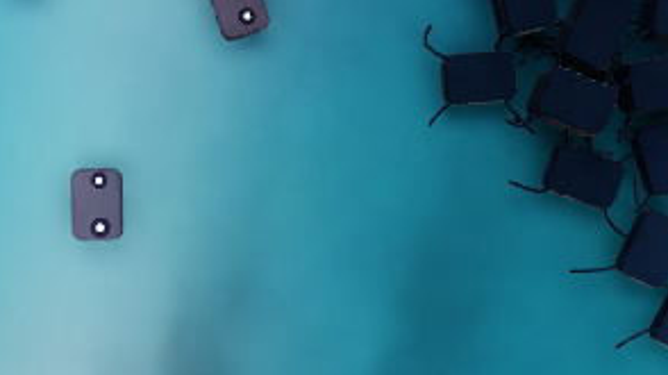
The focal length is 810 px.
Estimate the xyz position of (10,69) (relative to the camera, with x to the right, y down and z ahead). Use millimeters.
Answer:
(-84, -31, 202)

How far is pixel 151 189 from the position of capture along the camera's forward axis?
208mm

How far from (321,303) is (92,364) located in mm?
62

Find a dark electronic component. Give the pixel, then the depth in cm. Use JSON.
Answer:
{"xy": [664, 244], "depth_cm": 22.2}

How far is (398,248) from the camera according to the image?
0.711 ft

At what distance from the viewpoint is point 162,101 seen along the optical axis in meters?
0.208

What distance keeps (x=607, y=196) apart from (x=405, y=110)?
5.6 centimetres

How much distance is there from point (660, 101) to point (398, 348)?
9.1cm

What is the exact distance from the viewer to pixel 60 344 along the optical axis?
20.5 centimetres

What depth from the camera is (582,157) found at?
0.717ft

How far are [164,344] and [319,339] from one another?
4.1 centimetres

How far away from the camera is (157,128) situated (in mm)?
208

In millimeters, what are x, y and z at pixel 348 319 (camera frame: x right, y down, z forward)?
(3, 35, 215)

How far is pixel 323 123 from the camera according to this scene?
8.40 inches

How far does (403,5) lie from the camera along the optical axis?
21.6cm
